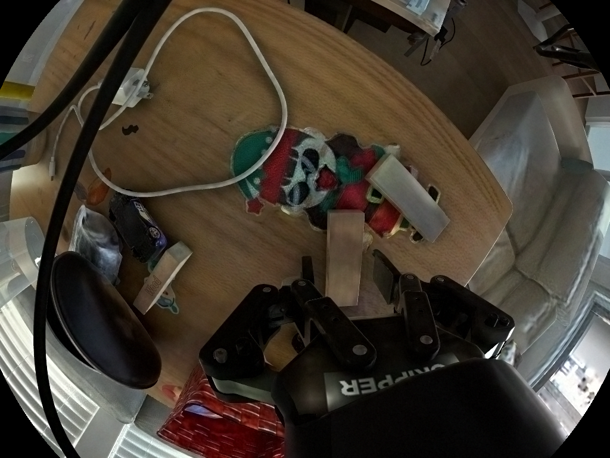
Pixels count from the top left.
Query: For this image, determine the depth of the toy car near [126, 208].
Result: 14.6 centimetres
Query: Could you estimate how far the small wooden block near [151, 294] is from the camera?
Result: 15.8 centimetres
Query: What's the camera depth reading for the black case near [109, 340]?
Result: 12.3 centimetres
Query: Pixel [295, 297] is how far from the camera?
Result: 11.3 centimetres
